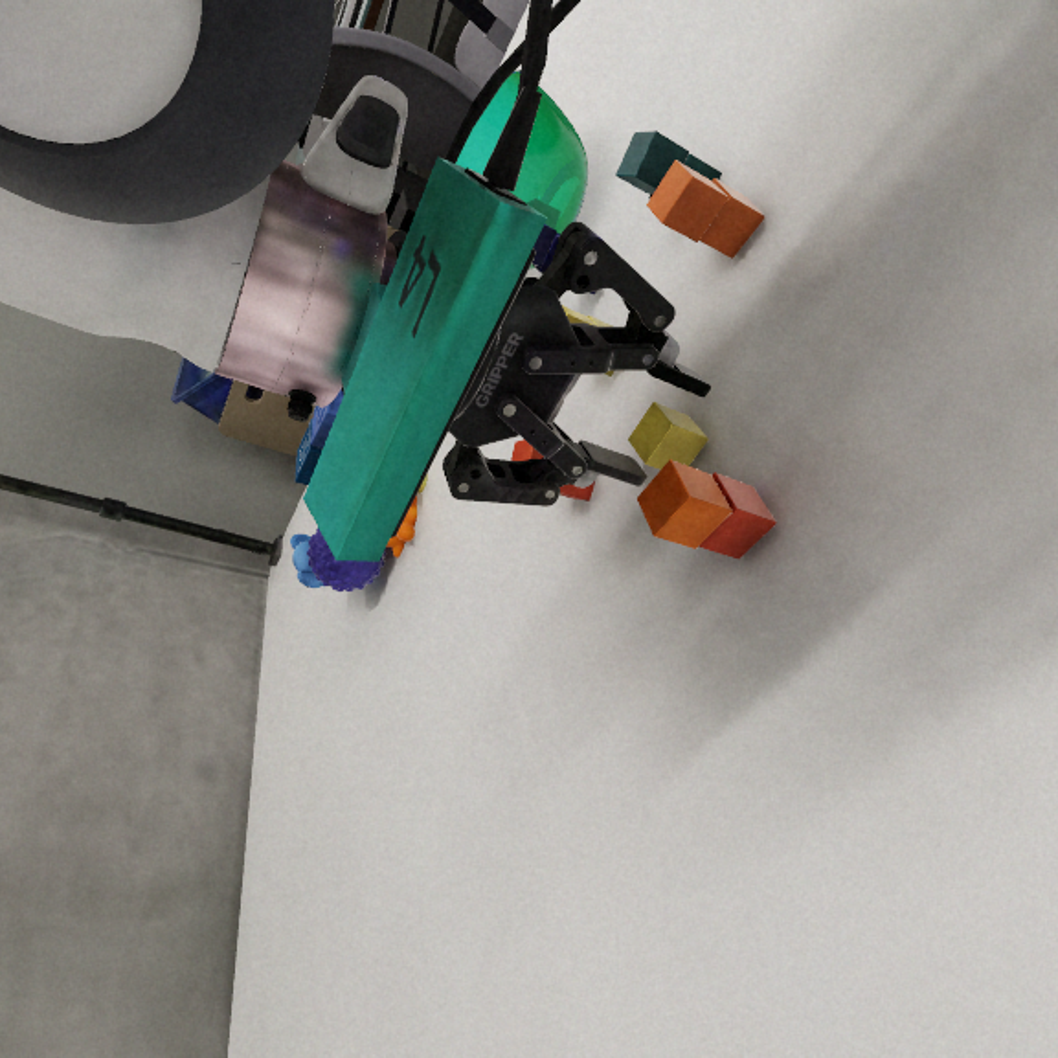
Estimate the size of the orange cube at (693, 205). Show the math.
Actual size ≈ 3.5 cm
Opposite edges: (659, 184), (714, 219)
Size in pixels = √((714 − 659)² + (219 − 184)²) = 65 px
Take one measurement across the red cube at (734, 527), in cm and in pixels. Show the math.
Actual size ≈ 3.4 cm
Opposite edges: (726, 554), (749, 485)
Size in pixels = √((749 − 726)² + (554 − 485)²) = 73 px
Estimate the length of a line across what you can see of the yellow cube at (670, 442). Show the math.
Actual size ≈ 3.5 cm
Opposite edges: (639, 421), (694, 458)
Size in pixels = √((694 − 639)² + (458 − 421)²) = 66 px
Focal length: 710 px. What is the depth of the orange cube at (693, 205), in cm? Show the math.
Distance = focal length × actual size / size in pixels = 710 × 3.5 / 65 = 38.2 cm
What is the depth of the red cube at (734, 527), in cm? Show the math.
Distance = focal length × actual size / size in pixels = 710 × 3.4 / 73 = 33.1 cm
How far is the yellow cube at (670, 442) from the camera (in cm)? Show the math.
Distance = focal length × actual size / size in pixels = 710 × 3.5 / 66 = 37.7 cm
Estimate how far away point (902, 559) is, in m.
0.263
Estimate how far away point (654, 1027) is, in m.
0.311
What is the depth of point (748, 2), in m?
0.436
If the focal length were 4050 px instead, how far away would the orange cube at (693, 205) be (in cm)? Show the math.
Distance = focal length × actual size / size in pixels = 4050 × 3.5 / 65 = 218.1 cm
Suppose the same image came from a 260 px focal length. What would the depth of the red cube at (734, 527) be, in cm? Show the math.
Distance = focal length × actual size / size in pixels = 260 × 3.4 / 73 = 12.1 cm
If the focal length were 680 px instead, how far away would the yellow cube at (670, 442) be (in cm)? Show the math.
Distance = focal length × actual size / size in pixels = 680 × 3.5 / 66 = 36.1 cm
